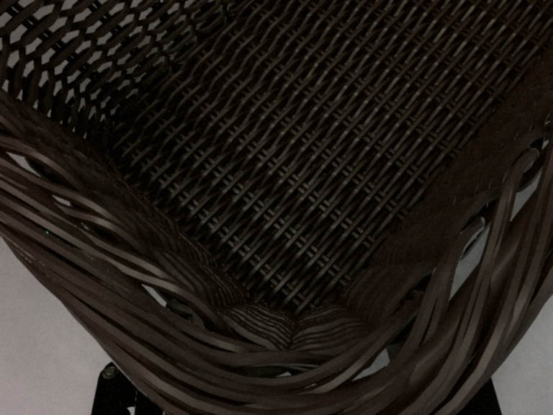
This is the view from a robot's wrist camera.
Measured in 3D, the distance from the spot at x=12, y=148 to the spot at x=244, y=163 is 10.9 centimetres.
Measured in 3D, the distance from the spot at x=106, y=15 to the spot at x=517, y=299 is 17.3 centimetres.
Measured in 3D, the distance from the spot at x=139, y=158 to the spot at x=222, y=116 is 4.0 centimetres.
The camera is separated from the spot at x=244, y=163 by 21.1 centimetres.
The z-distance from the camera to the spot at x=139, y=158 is 21.0 centimetres.
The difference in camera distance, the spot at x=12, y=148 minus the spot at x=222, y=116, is -10.4 centimetres.
